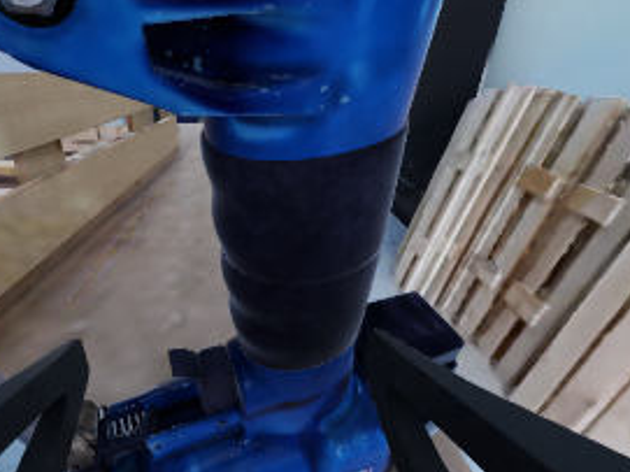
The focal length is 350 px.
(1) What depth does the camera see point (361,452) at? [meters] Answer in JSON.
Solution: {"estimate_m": 0.160}
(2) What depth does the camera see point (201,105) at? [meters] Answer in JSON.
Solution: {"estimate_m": 0.058}
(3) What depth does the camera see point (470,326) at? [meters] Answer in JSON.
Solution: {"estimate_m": 1.745}
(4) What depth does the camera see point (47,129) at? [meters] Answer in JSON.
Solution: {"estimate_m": 0.336}
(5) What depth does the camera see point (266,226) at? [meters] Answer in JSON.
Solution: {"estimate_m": 0.085}
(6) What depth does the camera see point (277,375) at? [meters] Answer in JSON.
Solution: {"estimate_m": 0.133}
